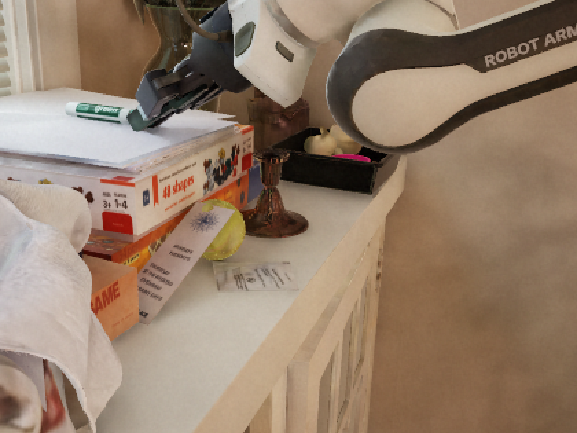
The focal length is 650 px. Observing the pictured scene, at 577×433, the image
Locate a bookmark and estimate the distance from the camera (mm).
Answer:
[201, 232], 626 mm

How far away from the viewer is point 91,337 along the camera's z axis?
1.326 ft

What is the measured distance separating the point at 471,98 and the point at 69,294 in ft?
1.006

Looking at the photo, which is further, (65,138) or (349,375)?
(349,375)

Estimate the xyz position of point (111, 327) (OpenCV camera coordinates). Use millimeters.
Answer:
(-140, 88, 517)

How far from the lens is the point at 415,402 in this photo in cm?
127.6

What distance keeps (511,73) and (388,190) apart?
1.767ft

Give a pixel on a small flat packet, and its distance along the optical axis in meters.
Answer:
(267,281), 0.628 meters

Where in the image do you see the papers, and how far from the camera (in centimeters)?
[94, 147], 61.4 centimeters

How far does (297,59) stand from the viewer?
557 mm

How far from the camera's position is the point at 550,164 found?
105.1 cm

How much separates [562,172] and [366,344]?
17.37 inches

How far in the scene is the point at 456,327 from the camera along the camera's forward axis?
119.7 centimetres

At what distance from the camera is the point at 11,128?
68.3 centimetres

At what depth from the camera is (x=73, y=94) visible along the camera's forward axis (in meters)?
0.867

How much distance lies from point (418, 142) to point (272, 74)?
13.3 cm

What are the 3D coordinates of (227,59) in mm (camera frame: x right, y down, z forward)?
(-55, -141, 585)

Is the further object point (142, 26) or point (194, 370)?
point (142, 26)

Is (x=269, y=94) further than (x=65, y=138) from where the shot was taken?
No

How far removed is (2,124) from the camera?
70.0cm

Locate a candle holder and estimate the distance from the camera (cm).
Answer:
(282, 220), 76.4 cm
